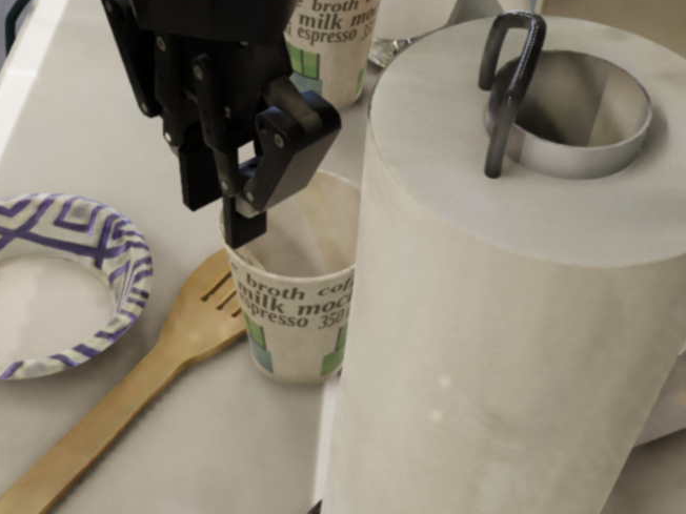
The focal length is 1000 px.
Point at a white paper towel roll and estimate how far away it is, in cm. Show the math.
Pixel: (482, 461)
Edge pixels: (354, 277), (645, 420)
Apparent size = √((645 - 354)² + (420 - 277)²) = 324 px
True size ≈ 10.0 cm
Depth = focal length × true size / apparent size = 1000 × 10.0 / 324 = 30.9 cm
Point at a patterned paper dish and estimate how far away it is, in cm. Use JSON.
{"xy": [78, 296], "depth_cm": 64.3}
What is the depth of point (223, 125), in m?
0.42
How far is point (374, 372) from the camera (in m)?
0.32
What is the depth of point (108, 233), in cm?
64.2
